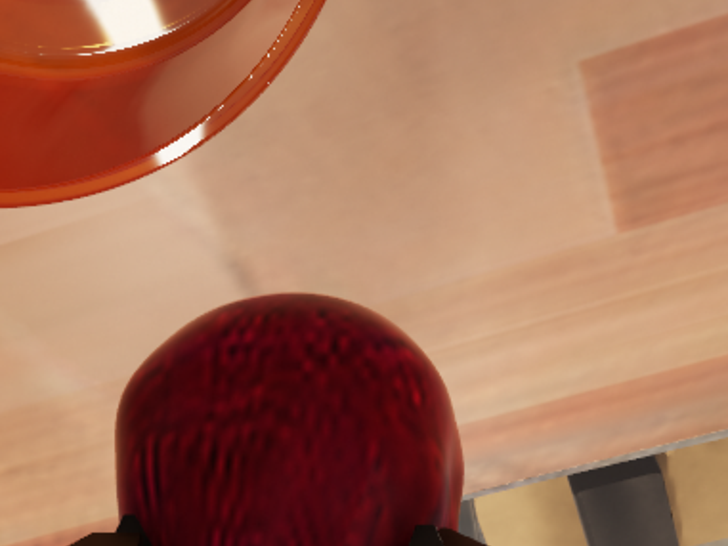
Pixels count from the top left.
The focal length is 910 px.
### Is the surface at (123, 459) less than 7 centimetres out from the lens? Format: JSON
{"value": false}

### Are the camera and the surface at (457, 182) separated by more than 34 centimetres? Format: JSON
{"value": false}

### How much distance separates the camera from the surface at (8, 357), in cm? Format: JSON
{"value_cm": 15.6}

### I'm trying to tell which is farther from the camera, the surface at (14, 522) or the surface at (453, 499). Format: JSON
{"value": "surface at (14, 522)"}

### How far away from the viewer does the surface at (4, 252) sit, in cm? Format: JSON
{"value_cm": 14.5}

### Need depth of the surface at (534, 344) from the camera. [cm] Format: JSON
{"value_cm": 15.7}

